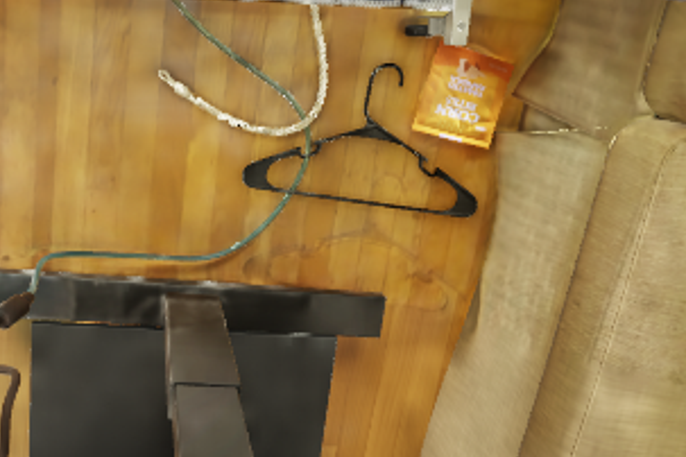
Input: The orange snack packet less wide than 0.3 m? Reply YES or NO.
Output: YES
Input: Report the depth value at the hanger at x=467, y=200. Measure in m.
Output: Maybe 1.3 m.
